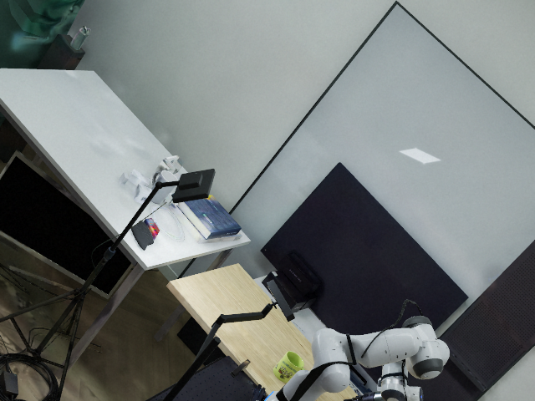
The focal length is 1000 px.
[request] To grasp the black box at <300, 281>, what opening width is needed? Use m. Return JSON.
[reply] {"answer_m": 0.11}
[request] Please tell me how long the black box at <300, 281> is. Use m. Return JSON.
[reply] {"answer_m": 0.21}
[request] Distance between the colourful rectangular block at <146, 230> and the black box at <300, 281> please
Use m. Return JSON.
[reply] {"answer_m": 0.96}
